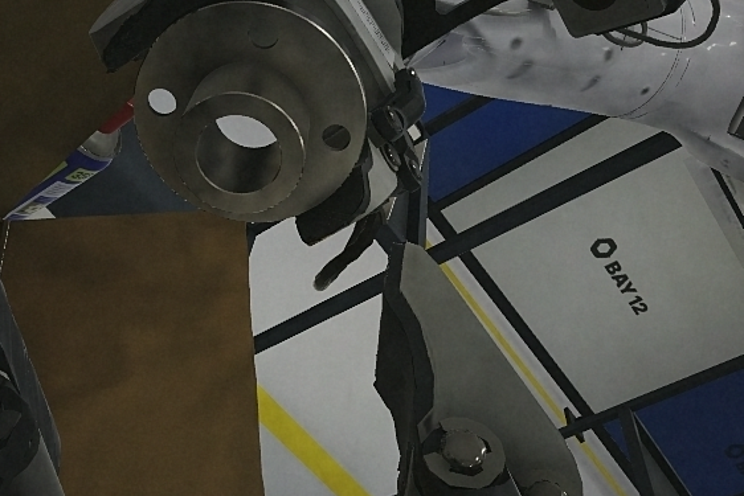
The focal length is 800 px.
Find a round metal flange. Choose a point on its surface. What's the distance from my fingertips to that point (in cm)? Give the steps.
Where the fingertips would meet: at (218, 253), depth ~ 13.6 cm
Round metal flange: at (307, 77), depth ~ 18.2 cm
Ahead = object depth - fingertip depth = 18.2 - 13.6 = 4.6 cm
Right of the fingertips ~ 1.4 cm
Down from the fingertips ~ -4.0 cm
Straight-line distance = sqrt(ahead**2 + right**2 + down**2) = sqrt(4.6**2 + 1.4**2 + (-4.0)**2) = 6.3 cm
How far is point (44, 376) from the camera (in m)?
0.343
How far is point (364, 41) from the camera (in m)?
0.247
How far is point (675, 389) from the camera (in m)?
1.520
